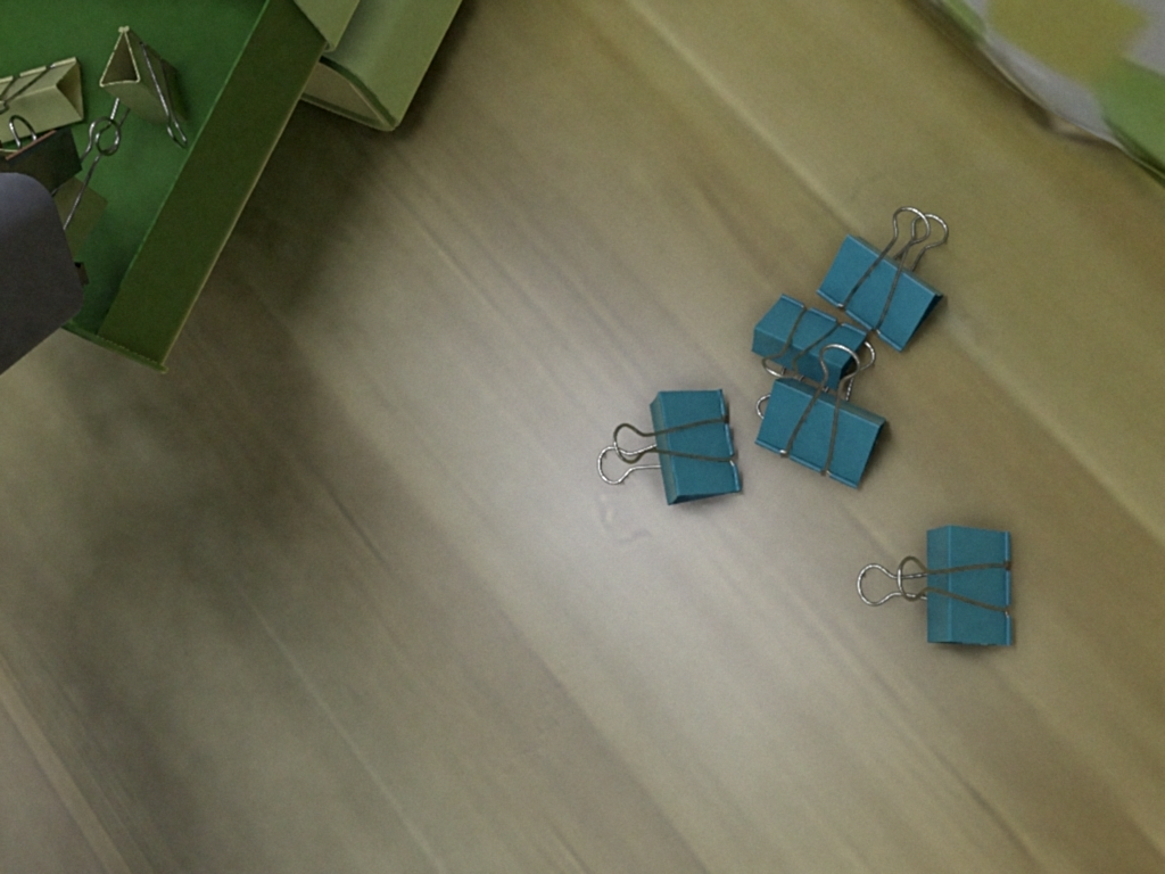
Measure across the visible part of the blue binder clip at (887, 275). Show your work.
Physical size ≈ 5.6 cm
Opposite edges: (855, 321), (932, 213)
Size in pixels = √((932 − 855)² + (321 − 213)²) = 133 px
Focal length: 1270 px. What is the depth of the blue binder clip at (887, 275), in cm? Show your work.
Depth = focal length × physical size / size in pixels = 1270 × 5.6 / 133 = 53.5 cm
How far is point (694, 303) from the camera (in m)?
0.55
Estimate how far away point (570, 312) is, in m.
0.56
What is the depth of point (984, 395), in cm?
51.3
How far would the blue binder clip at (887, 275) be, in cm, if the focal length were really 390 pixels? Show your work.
Depth = focal length × physical size / size in pixels = 390 × 5.6 / 133 = 16.4 cm
